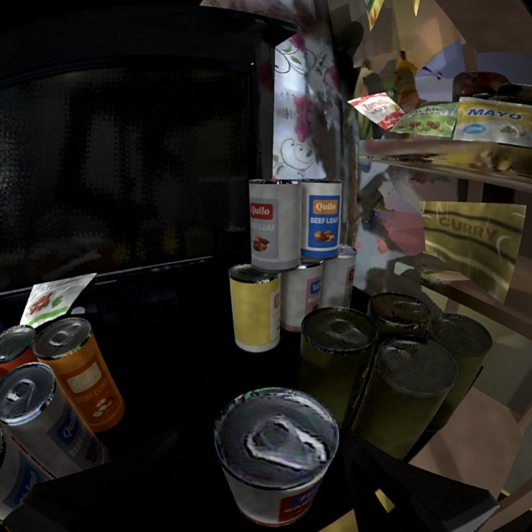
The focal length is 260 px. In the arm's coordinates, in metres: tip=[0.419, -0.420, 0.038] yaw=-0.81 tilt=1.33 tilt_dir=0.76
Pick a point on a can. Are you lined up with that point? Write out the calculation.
Can: pixel (394, 411)
Spot straight below the gripper: (264, 488)
Offset right in the picture ≈ 0.073 m
Offset up in the picture ≈ 0.013 m
Picture right, in the arm's axes = (cos(yaw), sin(yaw)) = (cos(-0.81), sin(-0.81)) = (0.689, -0.724)
Picture up, in the arm's axes = (-sin(yaw), cos(yaw)) = (0.724, 0.689)
Move = offset right * picture right + offset up * picture up = 0.073 * (0.689, -0.724) + 0.013 * (0.724, 0.689) = (0.060, -0.044) m
New position = tip + move = (0.419, -0.420) + (0.060, -0.044) = (0.479, -0.464) m
Distance to move = sqrt(0.060^2 + (-0.044)^2) = 0.074 m
Lined up (within 0.02 m)? 0.074 >= 0.02, so no
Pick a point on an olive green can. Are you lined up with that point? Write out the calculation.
Olive green can: pixel (337, 359)
Spot straight below the gripper: (264, 488)
Offset right in the picture ≈ 0.045 m
Offset up in the picture ≈ 0.049 m
Picture right, in the arm's axes = (cos(yaw), sin(yaw)) = (cos(-0.81), sin(-0.81)) = (0.689, -0.724)
Picture up, in the arm's axes = (-sin(yaw), cos(yaw)) = (0.724, 0.689)
Move = offset right * picture right + offset up * picture up = 0.045 * (0.689, -0.724) + 0.049 * (0.724, 0.689) = (0.066, 0.001) m
New position = tip + move = (0.419, -0.420) + (0.066, 0.001) = (0.485, -0.419) m
Distance to move = sqrt(0.066^2 + 0.001^2) = 0.066 m
Lined up (within 0.02 m)? 0.066 >= 0.02, so no
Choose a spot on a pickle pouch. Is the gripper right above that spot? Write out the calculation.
Pickle pouch: pixel (427, 116)
Spot straight below the gripper: (264, 488)
Offset right in the picture ≈ 0.229 m
Offset up in the picture ≈ 0.252 m
Picture right, in the arm's axes = (cos(yaw), sin(yaw)) = (cos(-0.81), sin(-0.81)) = (0.689, -0.724)
Picture up, in the arm's axes = (-sin(yaw), cos(yaw)) = (0.724, 0.689)
Move = offset right * picture right + offset up * picture up = 0.229 * (0.689, -0.724) + 0.252 * (0.724, 0.689) = (0.340, 0.008) m
New position = tip + move = (0.419, -0.420) + (0.340, 0.008) = (0.759, -0.412) m
Distance to move = sqrt(0.340^2 + 0.008^2) = 0.340 m
Lined up (within 0.02 m)? 0.340 >= 0.02, so no
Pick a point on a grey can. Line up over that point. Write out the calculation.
Grey can: pixel (270, 196)
Spot straight below the gripper: (264, 488)
Offset right in the picture ≈ 0.009 m
Offset up in the picture ≈ 0.169 m
Picture right, in the arm's axes = (cos(yaw), sin(yaw)) = (cos(-0.81), sin(-0.81)) = (0.689, -0.724)
Picture up, in the arm's axes = (-sin(yaw), cos(yaw)) = (0.724, 0.689)
Move = offset right * picture right + offset up * picture up = 0.009 * (0.689, -0.724) + 0.169 * (0.724, 0.689) = (0.129, 0.110) m
New position = tip + move = (0.419, -0.420) + (0.129, 0.110) = (0.548, -0.310) m
Distance to move = sqrt(0.129^2 + 0.110^2) = 0.170 m
Lined up before the move (within 0.02 m)? 0.170 >= 0.02, so no
